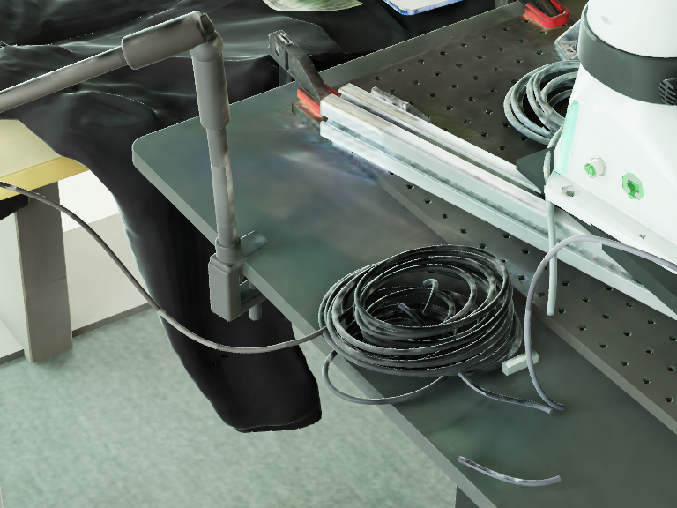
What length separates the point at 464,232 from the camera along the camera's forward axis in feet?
5.602

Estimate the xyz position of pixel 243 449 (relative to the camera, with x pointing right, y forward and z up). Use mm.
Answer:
(-119, 2560, -246)

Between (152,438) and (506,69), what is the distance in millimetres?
881

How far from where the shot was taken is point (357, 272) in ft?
5.363

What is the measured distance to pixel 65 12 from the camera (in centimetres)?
200.4

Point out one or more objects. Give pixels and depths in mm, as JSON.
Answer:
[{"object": "coiled grey cable", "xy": [569, 70], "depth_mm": 1883}, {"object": "coiled black cable", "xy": [354, 350], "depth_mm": 1553}]

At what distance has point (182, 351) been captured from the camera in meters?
2.061

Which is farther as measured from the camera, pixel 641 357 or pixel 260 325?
pixel 260 325

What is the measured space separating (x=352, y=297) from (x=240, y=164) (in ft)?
0.678

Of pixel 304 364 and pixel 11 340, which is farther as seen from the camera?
pixel 11 340

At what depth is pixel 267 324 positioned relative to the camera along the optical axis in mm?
2096

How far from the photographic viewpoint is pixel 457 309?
164.0cm

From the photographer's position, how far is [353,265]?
5.518 feet

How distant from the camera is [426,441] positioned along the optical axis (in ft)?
4.994

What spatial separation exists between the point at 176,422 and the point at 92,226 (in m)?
0.419

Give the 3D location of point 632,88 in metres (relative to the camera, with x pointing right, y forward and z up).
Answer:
(0.229, 1.582, 0.129)

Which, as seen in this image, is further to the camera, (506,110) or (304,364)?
(304,364)

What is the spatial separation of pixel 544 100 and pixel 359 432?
866 mm
